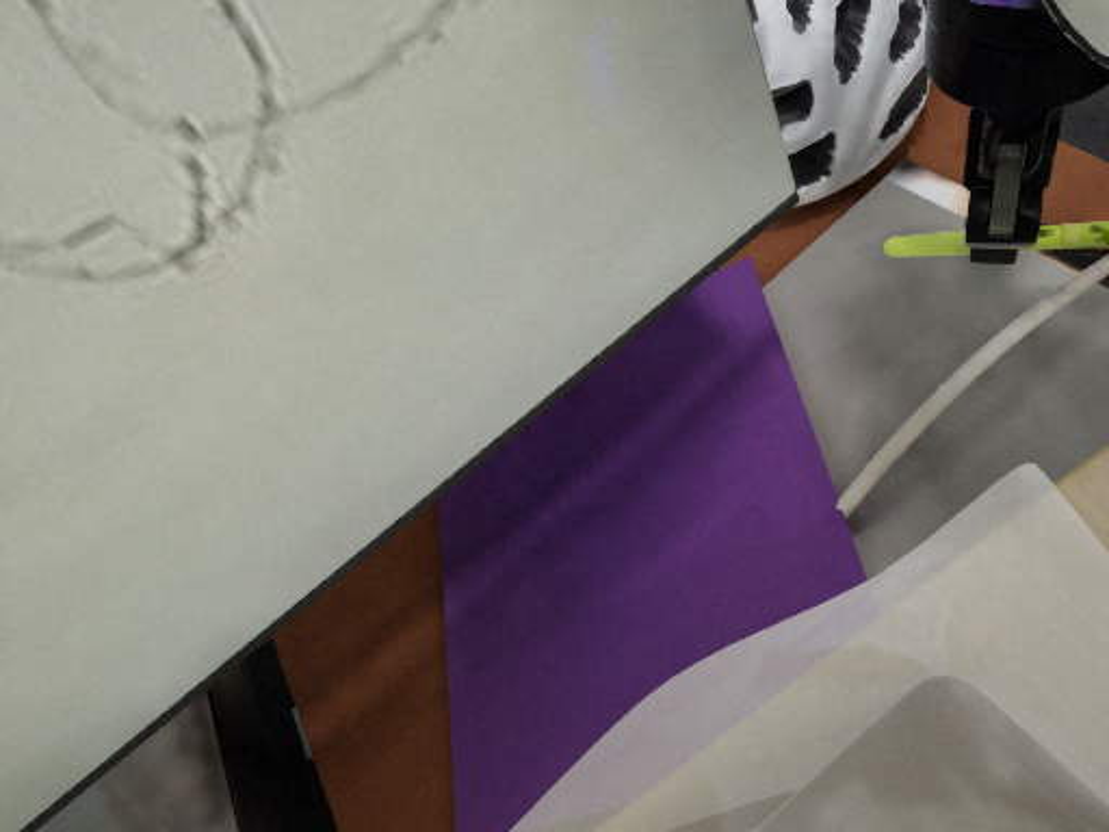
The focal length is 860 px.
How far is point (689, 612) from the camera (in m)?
0.438
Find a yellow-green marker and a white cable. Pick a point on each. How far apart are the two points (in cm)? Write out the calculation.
Yellow-green marker: at (908, 243), depth ≈ 46.6 cm
White cable: at (1092, 276), depth ≈ 41.0 cm
Gap in the image plane ≈ 7.0 cm
Depth gap = 46.6 - 41.0 = 5.6 cm
Distance = √(gap in the image plane² + depth gap²) = √(7.0² + 5.6²) = 9.0 cm
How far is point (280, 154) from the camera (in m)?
0.282
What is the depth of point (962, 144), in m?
0.539
